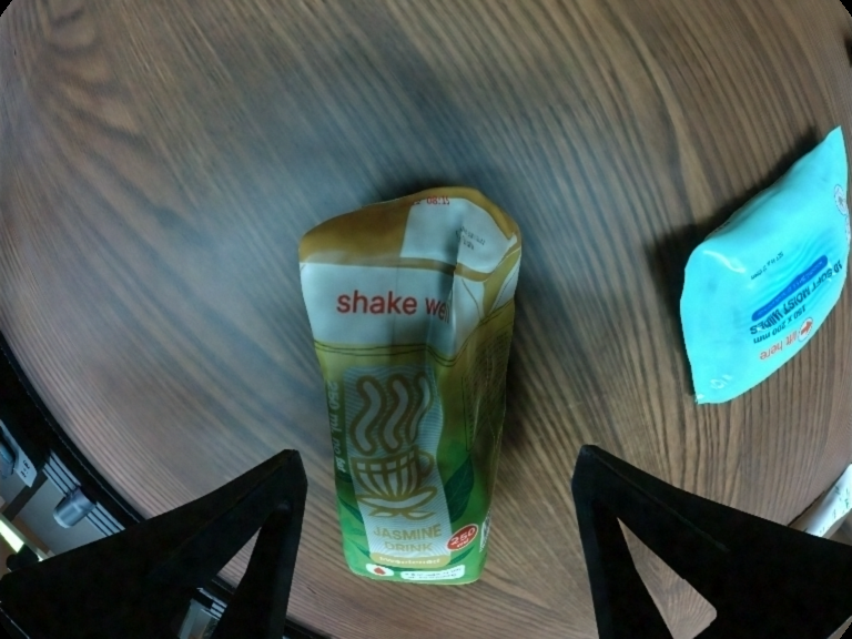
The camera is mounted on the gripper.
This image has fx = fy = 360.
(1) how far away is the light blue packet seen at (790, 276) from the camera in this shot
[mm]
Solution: approx. 83 millimetres
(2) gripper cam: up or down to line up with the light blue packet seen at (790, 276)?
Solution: up
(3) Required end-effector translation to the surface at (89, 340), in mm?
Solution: 170 millimetres left, 18 millimetres up and 38 millimetres forward
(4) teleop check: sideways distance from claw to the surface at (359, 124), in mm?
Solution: 24 millimetres left
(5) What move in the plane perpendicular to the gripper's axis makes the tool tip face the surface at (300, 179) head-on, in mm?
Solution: 43 millimetres left and 75 millimetres up
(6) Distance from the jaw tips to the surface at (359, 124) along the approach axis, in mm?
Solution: approx. 37 millimetres
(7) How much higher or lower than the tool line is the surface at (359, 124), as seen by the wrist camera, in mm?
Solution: 90 millimetres up
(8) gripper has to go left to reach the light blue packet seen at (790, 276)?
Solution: no
